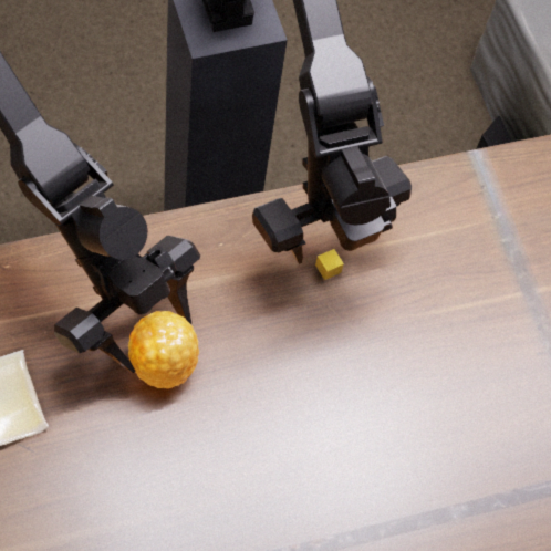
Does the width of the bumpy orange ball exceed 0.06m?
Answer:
Yep
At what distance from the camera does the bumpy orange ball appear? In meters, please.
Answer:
1.40m
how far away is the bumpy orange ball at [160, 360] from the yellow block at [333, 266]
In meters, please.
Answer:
0.27m
